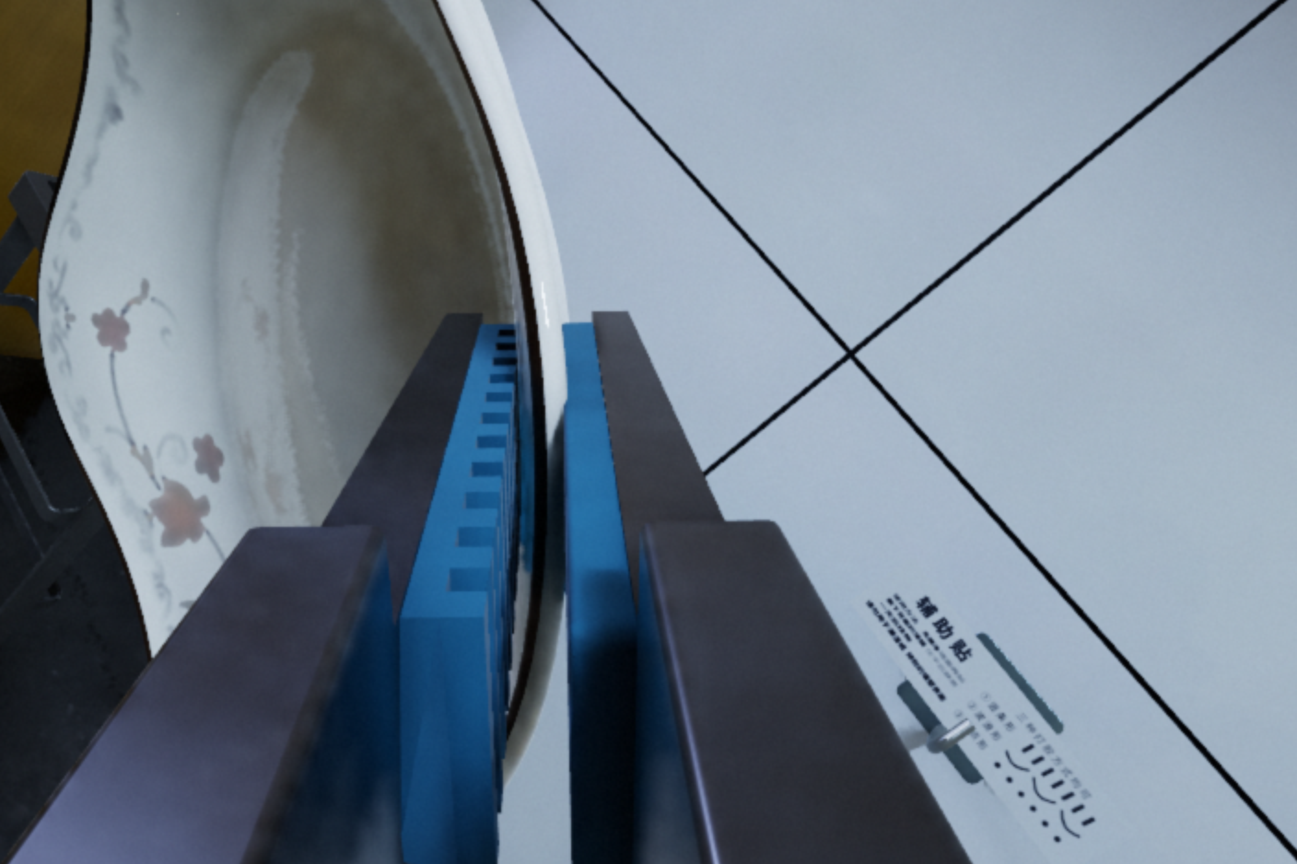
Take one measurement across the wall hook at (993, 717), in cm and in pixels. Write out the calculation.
Physical span ≈ 4.1 cm
Opposite edges: (947, 757), (1031, 685)
Span in the image = sqrt((1031 - 947)^2 + (757 - 685)^2) = 111 px
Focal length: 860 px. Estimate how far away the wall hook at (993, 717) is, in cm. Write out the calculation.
Depth = focal length * physical span / span in the image = 860 * 4.1 / 111 = 31.8 cm
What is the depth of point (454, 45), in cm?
7.5
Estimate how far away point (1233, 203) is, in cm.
30.0
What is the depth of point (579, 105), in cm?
43.5
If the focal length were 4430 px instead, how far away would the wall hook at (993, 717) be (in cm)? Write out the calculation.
Depth = focal length * physical span / span in the image = 4430 * 4.1 / 111 = 163.6 cm
